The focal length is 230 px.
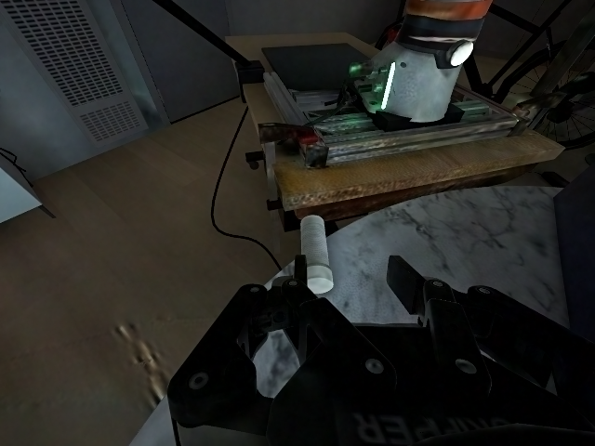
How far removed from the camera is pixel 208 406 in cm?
6.0

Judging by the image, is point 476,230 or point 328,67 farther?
point 328,67

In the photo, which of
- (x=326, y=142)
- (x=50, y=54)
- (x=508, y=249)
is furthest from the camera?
(x=50, y=54)

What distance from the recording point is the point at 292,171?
0.414m

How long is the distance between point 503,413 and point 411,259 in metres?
0.224

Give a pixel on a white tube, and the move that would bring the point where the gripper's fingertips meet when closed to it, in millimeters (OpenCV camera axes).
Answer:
(313,229), offset (-16, -23, 92)

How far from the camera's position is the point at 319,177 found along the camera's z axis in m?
0.404

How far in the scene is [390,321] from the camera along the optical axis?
22.1cm

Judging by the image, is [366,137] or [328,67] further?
[328,67]

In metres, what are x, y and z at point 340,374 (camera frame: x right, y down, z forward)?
(0.013, 0.045, 0.068)

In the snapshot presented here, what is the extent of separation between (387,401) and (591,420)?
0.187 feet

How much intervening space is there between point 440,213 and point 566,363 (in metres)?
0.278

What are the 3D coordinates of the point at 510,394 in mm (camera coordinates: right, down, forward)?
(58, 47, 63)

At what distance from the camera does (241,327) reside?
85mm

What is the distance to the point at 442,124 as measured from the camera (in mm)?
465

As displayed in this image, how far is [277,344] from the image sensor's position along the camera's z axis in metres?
0.207

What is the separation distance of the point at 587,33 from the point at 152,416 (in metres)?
0.871

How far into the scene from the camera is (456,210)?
321 mm
